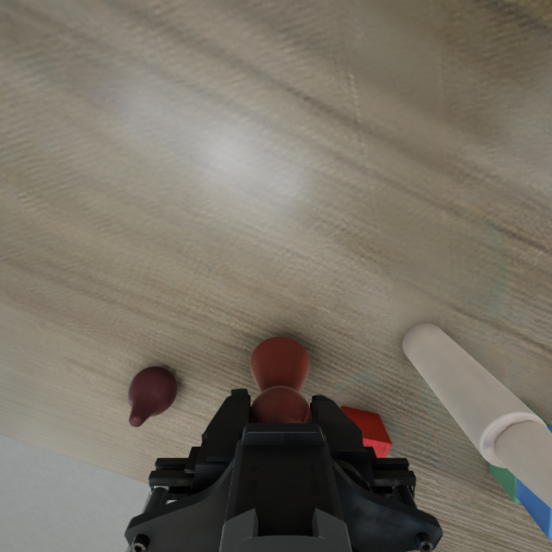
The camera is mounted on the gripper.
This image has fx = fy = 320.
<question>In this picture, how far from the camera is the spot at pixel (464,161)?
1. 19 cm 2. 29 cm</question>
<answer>1</answer>
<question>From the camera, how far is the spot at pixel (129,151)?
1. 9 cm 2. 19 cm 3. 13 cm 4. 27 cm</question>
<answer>2</answer>
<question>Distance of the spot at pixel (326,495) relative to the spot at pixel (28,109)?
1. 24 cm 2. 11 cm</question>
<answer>1</answer>
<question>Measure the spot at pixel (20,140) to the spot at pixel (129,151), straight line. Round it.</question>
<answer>6 cm</answer>
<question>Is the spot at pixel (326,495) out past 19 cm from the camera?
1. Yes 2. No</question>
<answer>2</answer>
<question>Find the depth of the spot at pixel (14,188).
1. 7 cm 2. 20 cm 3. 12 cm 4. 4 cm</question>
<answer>2</answer>
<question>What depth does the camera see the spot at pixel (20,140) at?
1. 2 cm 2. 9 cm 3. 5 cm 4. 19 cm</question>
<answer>4</answer>
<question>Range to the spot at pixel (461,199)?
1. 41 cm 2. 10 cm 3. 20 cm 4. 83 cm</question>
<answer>3</answer>
